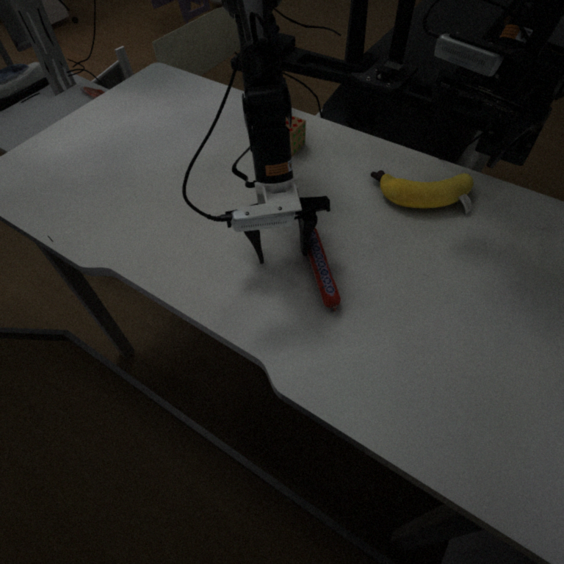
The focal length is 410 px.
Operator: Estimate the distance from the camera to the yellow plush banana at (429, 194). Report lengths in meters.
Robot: About 0.74m.
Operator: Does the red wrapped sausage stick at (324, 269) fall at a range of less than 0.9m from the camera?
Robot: Yes.
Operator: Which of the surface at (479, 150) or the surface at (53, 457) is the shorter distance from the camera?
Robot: The surface at (479, 150).
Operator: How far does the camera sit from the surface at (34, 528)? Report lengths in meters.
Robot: About 1.14m.
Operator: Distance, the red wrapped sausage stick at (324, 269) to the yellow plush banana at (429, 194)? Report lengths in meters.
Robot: About 0.25m.
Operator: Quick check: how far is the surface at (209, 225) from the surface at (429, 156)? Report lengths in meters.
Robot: About 0.48m.
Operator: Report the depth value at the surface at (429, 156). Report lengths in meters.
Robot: About 0.86m.
